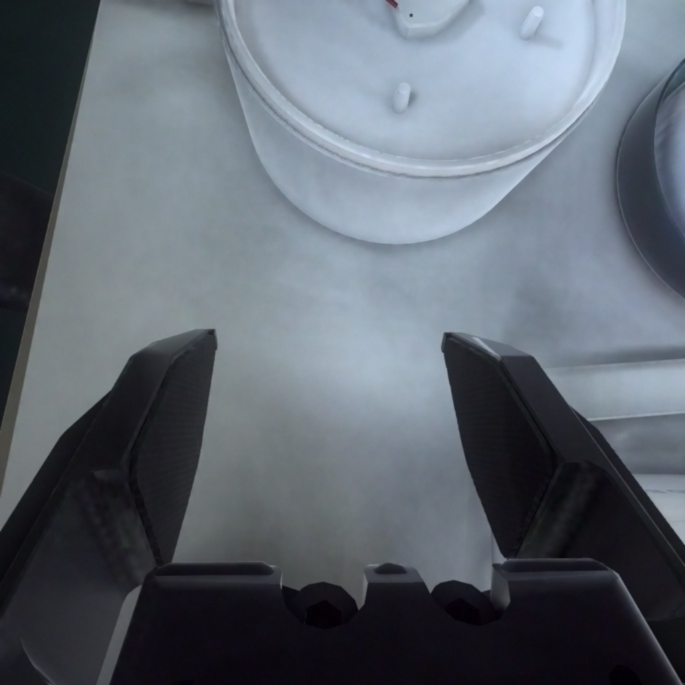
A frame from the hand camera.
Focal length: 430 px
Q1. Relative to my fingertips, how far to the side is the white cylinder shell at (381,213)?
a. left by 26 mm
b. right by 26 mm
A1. b.

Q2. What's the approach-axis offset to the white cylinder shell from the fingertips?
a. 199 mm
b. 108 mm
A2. b.

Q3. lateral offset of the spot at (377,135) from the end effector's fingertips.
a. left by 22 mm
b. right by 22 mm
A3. b.

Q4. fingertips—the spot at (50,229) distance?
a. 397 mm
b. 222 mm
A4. b.

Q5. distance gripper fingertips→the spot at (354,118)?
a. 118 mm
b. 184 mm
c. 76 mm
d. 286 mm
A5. a.

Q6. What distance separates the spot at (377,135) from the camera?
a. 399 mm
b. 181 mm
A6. b.

